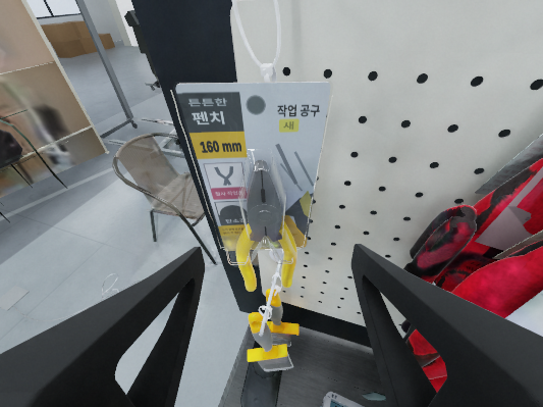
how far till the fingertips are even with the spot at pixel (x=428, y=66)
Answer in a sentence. The fingertips would draw level with the spot at pixel (x=428, y=66) after a forward move of 7.7 cm.
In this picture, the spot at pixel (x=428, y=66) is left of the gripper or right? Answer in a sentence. The spot at pixel (x=428, y=66) is positioned to the gripper's right.
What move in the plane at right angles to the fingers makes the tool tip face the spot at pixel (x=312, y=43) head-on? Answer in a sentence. Along its own axes, the gripper should go toward the spot at pixel (x=312, y=43) by 2.3 cm right and 9.3 cm up.
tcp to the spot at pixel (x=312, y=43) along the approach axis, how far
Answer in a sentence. In the pointing direction, the distance still to close between the jaws and the spot at pixel (x=312, y=43) is 9.7 cm.
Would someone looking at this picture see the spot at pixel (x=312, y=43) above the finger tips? Yes.
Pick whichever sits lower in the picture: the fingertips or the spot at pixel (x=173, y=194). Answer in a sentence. In the picture, the fingertips appear lower than the spot at pixel (x=173, y=194).
